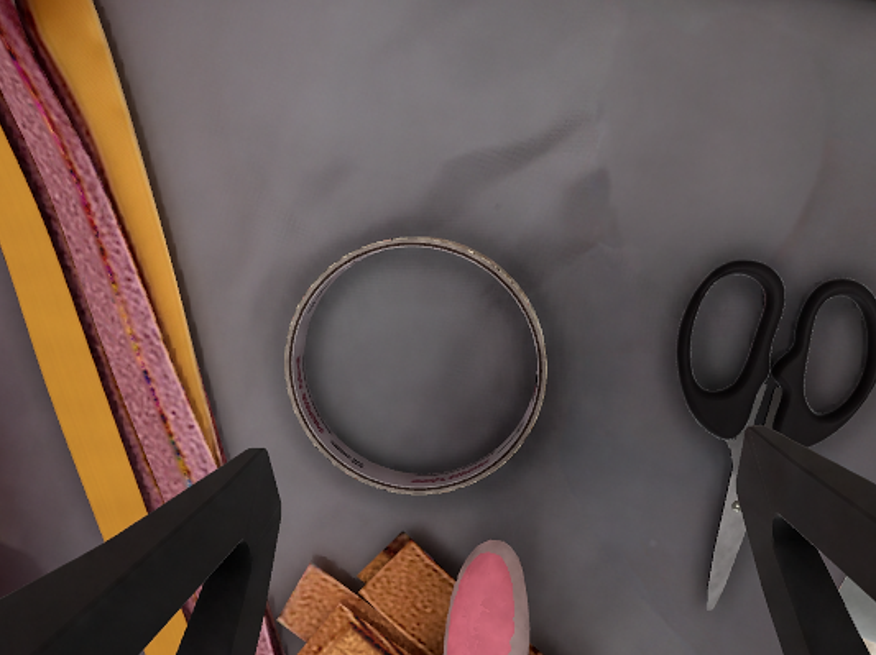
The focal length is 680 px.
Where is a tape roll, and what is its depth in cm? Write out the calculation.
Pixel: (295, 363)
Edge pixels: (284, 365), (547, 365)
Span in the image = 547 - 284 = 263 px
Physical span: about 8.1 cm
Depth = focal length * physical span / span in the image = 680 * 8.1 / 263 = 20.9 cm
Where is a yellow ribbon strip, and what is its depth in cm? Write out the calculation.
Pixel: (82, 419)
Edge pixels: (26, 321), (73, 305)
Span in the image = sqrt((73 - 26)^2 + (321 - 305)^2) = 50 px
Physical span: about 1.6 cm
Depth = focal length * physical span / span in the image = 680 * 1.6 / 50 = 21.8 cm
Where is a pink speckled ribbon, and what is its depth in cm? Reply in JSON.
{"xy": [115, 289], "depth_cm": 21.2}
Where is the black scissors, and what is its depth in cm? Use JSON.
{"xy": [709, 407], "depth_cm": 21.3}
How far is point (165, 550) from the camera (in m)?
0.077
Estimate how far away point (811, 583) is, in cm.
9.8
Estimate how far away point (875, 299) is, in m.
0.207
